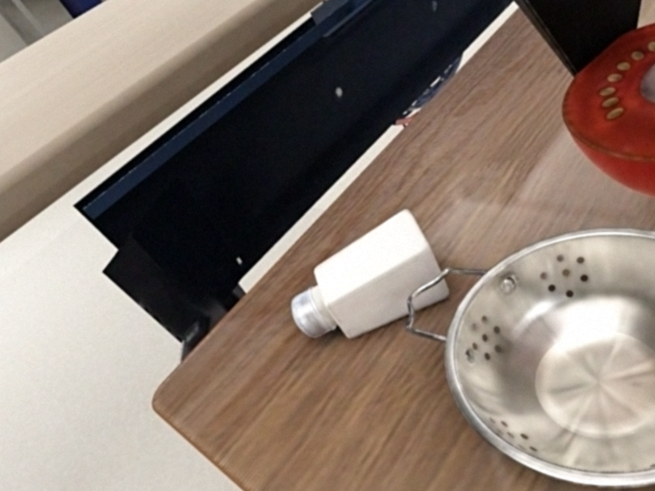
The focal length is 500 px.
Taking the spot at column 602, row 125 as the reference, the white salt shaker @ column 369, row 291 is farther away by 10.8 centimetres.
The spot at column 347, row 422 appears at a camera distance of 21.2 centimetres.
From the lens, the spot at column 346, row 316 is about 23.7 centimetres away.
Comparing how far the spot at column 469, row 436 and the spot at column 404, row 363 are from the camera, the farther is the spot at column 404, row 363.
